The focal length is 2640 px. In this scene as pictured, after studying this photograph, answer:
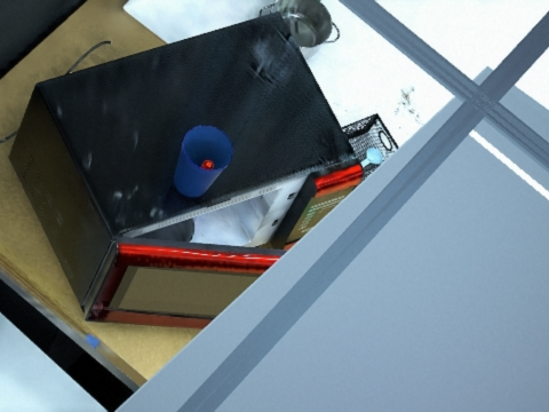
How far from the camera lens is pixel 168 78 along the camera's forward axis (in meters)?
4.539

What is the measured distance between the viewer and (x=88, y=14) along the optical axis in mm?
4914

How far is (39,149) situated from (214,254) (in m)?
0.378

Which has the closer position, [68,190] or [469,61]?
[68,190]

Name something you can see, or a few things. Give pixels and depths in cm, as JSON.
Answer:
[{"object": "black wire mesh basket", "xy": [355, 135], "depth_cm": 493.3}, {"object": "blue plastic cup", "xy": [195, 148], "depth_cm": 442.0}]

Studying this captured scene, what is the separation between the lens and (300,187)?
4569 millimetres

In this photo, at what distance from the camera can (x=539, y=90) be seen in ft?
16.751

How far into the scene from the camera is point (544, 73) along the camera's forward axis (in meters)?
5.129

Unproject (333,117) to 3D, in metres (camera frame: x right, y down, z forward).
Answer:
(0.102, -0.154, 4.592)

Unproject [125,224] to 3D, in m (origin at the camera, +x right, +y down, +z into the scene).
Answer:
(-0.247, 0.031, 4.383)

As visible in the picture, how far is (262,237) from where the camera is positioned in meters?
4.711

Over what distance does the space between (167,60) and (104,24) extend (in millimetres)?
389

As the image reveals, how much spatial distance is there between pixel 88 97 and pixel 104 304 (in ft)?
1.166

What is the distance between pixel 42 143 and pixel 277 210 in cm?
42.8

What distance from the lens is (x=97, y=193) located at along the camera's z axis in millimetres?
4396

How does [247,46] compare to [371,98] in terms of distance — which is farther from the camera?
[371,98]

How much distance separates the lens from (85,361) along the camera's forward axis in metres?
5.386
